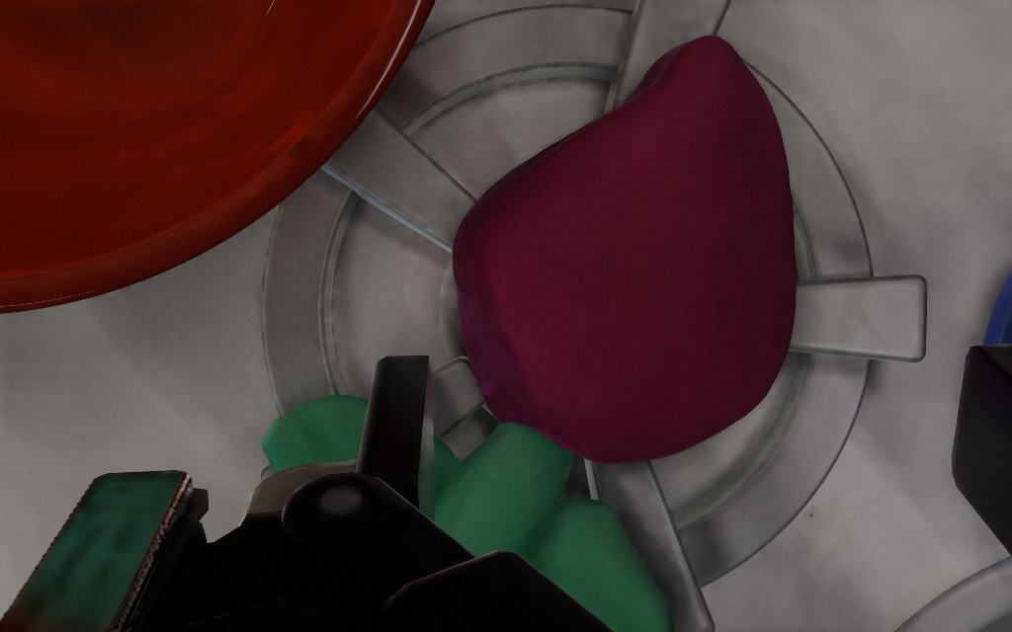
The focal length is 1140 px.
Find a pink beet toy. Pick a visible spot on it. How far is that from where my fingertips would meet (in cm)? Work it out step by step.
Where the fingertips would meet: pixel (686, 384), depth ≈ 16.9 cm
Pink beet toy: pixel (632, 298), depth ≈ 19.5 cm
Ahead = object depth − fingertip depth = 19.5 − 16.9 = 2.6 cm
Right of the fingertips ≈ -0.5 cm
Down from the fingertips ≈ -1.3 cm
Total distance = √(ahead² + right² + down²) = √(2.6² + (-0.5)² + (-1.3)²) = 2.9 cm
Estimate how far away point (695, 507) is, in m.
0.250
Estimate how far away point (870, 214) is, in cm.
25.5
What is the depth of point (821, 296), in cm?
22.9
